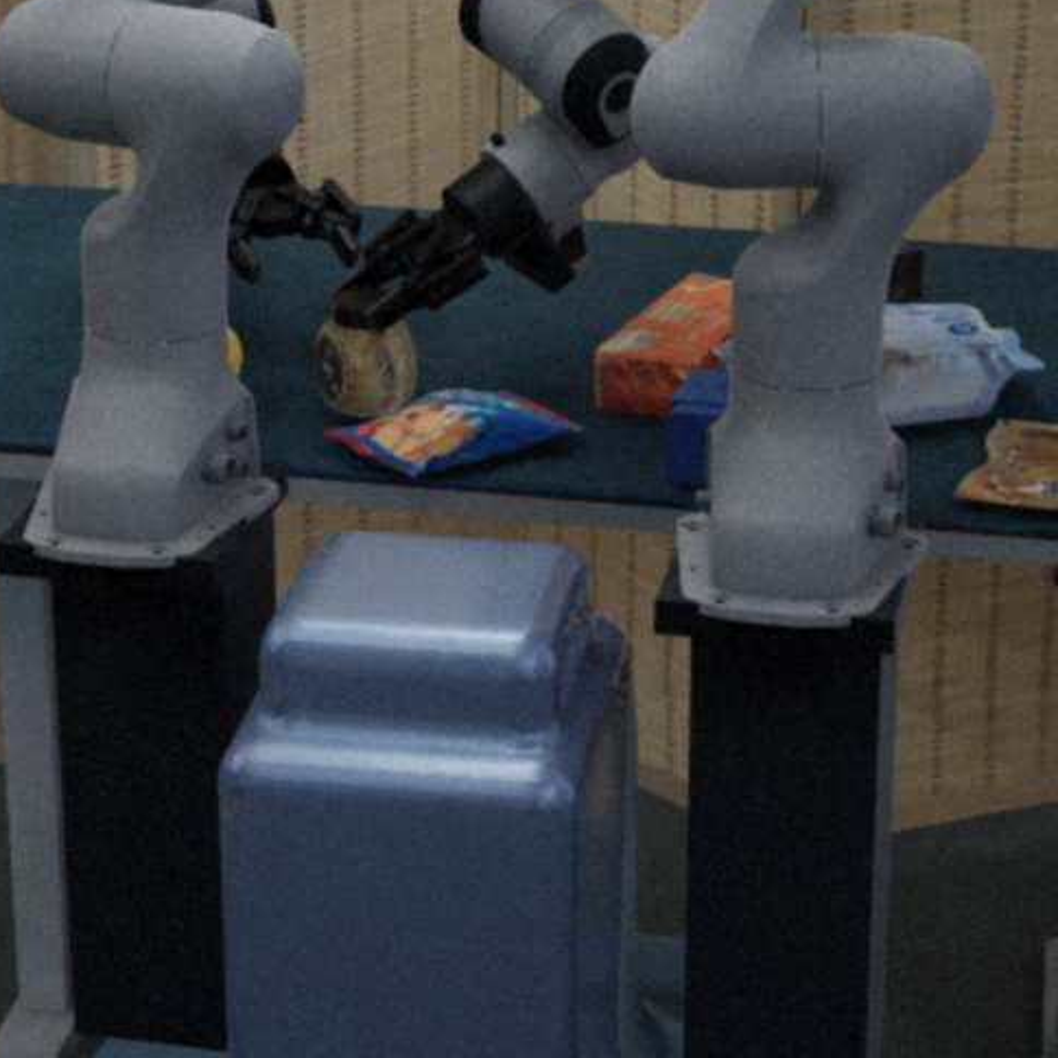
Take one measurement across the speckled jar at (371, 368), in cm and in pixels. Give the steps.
Physical size ~ 8.8 cm
Edge pixels: (317, 368), (417, 368)
Apparent size = 417 - 317 = 100 px
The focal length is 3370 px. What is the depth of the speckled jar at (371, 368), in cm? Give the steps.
Distance from the camera = focal length * physical size / apparent size = 3370 * 8.8 / 100 = 296.6 cm
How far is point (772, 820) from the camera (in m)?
2.522
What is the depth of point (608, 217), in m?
3.537
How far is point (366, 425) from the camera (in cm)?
275.0
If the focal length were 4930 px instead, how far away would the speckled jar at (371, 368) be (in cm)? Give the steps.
Distance from the camera = focal length * physical size / apparent size = 4930 * 8.8 / 100 = 433.8 cm
